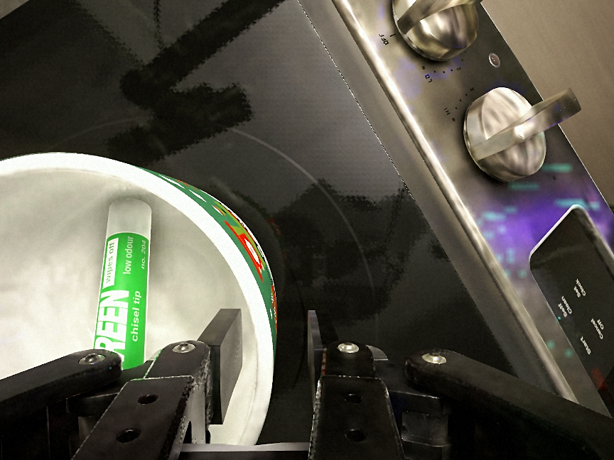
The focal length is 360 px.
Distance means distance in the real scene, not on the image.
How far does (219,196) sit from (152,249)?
44 mm

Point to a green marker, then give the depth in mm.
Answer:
(120, 267), 139 mm

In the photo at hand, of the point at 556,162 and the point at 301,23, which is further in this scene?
the point at 556,162

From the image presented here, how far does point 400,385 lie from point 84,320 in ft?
0.539

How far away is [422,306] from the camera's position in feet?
0.642

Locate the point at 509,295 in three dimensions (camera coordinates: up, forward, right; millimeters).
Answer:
(-35, 193, 107)

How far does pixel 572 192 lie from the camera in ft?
0.766

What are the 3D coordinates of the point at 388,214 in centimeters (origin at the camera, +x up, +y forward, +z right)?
(0.8, 19.2, 4.3)

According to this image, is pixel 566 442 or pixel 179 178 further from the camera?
pixel 179 178

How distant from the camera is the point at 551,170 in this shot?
0.228 meters

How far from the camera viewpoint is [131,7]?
0.593 ft

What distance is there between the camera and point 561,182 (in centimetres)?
23.0

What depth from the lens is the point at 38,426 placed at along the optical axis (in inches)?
2.78

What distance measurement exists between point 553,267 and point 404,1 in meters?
0.177

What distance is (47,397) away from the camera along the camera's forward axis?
0.218ft

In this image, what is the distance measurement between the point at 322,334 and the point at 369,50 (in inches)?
5.82

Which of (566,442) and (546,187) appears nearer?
(566,442)

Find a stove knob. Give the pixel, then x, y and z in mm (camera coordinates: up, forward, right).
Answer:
(504, 117), at (58, 188, 102)

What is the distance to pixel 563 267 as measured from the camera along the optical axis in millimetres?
228
